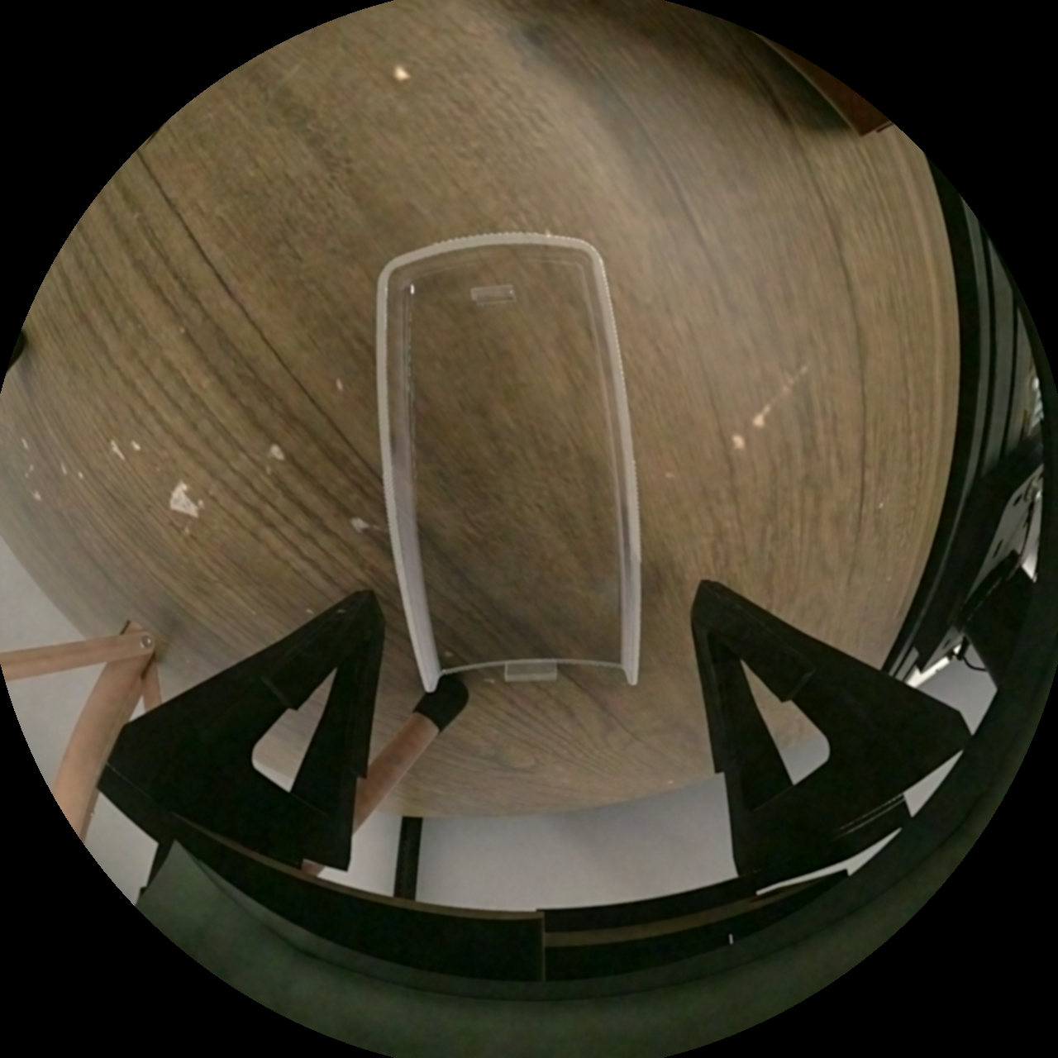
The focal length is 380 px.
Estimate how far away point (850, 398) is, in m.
0.077
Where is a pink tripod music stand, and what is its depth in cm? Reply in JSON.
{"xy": [126, 661], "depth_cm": 9.3}
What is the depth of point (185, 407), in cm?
7.6
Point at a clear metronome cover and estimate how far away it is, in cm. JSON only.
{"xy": [512, 421], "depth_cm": 8.3}
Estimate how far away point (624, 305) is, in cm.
6.9
